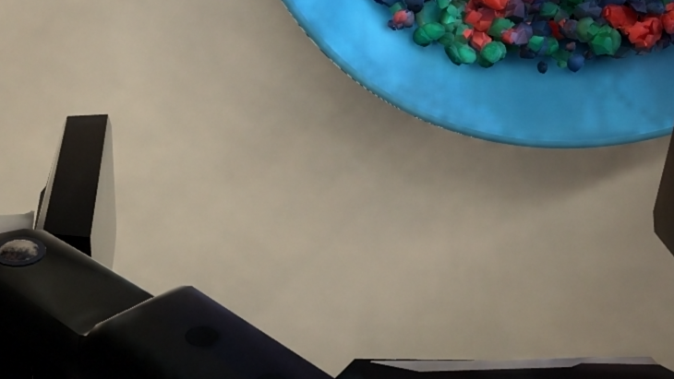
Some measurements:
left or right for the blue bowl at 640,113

Right.

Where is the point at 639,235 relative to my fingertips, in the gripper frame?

Right 125 mm / down 105 mm / forward 149 mm.

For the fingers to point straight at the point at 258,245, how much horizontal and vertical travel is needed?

Left 5 mm / down 110 mm.

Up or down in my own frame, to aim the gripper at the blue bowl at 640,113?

Down.

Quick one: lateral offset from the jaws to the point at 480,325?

Right 75 mm.

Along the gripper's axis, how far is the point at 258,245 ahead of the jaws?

154 mm.

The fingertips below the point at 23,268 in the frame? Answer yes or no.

No.

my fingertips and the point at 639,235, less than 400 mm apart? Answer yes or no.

Yes.

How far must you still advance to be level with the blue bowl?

88 mm.

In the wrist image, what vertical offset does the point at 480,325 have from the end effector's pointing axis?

Down 143 mm.

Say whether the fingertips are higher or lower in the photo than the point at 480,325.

Higher.

